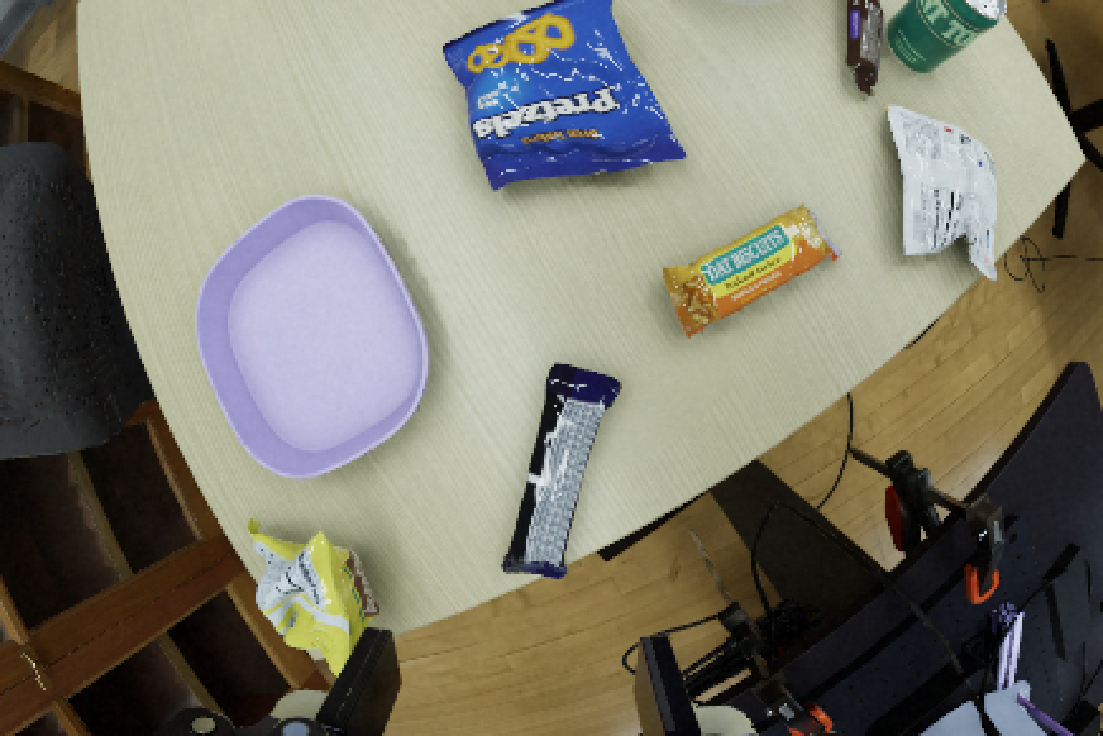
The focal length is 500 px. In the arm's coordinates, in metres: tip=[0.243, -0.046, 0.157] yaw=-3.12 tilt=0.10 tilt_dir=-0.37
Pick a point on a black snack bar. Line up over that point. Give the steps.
Black snack bar: at (545, 542)
Spot straight below the gripper: (564, 453)
Offset right in the picture ≈ -0.012 m
Offset up in the picture ≈ -0.065 m
Picture right, in the arm's axes = (cos(yaw), sin(yaw)) = (cos(-3.12), sin(-3.12)) = (-1.000, -0.022)
Picture up, in the arm's axes = (-sin(yaw), cos(yaw)) = (0.022, -1.000)
Move = offset right × picture right + offset up × picture up = -0.012 × (-1.000, -0.022) + (-0.065) × (0.022, -1.000) = (0.011, 0.065) m
Target = tip + move = (0.243, -0.046) + (0.011, 0.065) = (0.254, 0.019) m
Length of the move = √(0.011² + 0.065²) = 0.066 m
Lined up to begin with (within 0.02 m)? 0.066 ≥ 0.02, so no
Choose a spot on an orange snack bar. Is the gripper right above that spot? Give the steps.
Orange snack bar: at (765, 256)
Spot straight below the gripper: (564, 453)
Offset right in the picture ≈ 0.127 m
Offset up in the picture ≈ 0.124 m
Picture right, in the arm's axes = (cos(yaw), sin(yaw)) = (cos(-3.12), sin(-3.12)) = (-1.000, -0.022)
Picture up, in the arm's axes = (-sin(yaw), cos(yaw)) = (0.022, -1.000)
Move = offset right × picture right + offset up × picture up = 0.127 × (-1.000, -0.022) + 0.124 × (0.022, -1.000) = (-0.124, -0.127) m
Target = tip + move = (0.243, -0.046) + (-0.124, -0.127) = (0.119, -0.173) m
Length of the move = √((-0.124)² + (-0.127)²) = 0.177 m
Lined up (within 0.02 m)? 0.177 ≥ 0.02, so no
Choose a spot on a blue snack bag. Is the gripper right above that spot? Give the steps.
Blue snack bag: at (514, 79)
Spot straight below the gripper: (564, 453)
Offset right in the picture ≈ -0.028 m
Offset up in the picture ≈ 0.235 m
Picture right, in the arm's axes = (cos(yaw), sin(yaw)) = (cos(-3.12), sin(-3.12)) = (-1.000, -0.022)
Picture up, in the arm's axes = (-sin(yaw), cos(yaw)) = (0.022, -1.000)
Move = offset right × picture right + offset up × picture up = -0.028 × (-1.000, -0.022) + 0.235 × (0.022, -1.000) = (0.033, -0.234) m
Target = tip + move = (0.243, -0.046) + (0.033, -0.234) = (0.276, -0.280) m
Length of the move = √(0.033² + (-0.234)²) = 0.236 m
Lined up (within 0.02 m)? 0.236 ≥ 0.02, so no
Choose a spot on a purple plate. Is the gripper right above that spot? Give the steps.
Purple plate: at (327, 314)
Spot straight below the gripper: (564, 453)
Offset right in the picture ≈ -0.172 m
Offset up in the picture ≈ 0.088 m
Picture right, in the arm's axes = (cos(yaw), sin(yaw)) = (cos(-3.12), sin(-3.12)) = (-1.000, -0.022)
Picture up, in the arm's axes = (-sin(yaw), cos(yaw)) = (0.022, -1.000)
Move = offset right × picture right + offset up × picture up = -0.172 × (-1.000, -0.022) + 0.088 × (0.022, -1.000) = (0.174, -0.084) m
Target = tip + move = (0.243, -0.046) + (0.174, -0.084) = (0.417, -0.130) m
Length of the move = √(0.174² + (-0.084)²) = 0.193 m
Lined up (within 0.02 m)? 0.193 ≥ 0.02, so no
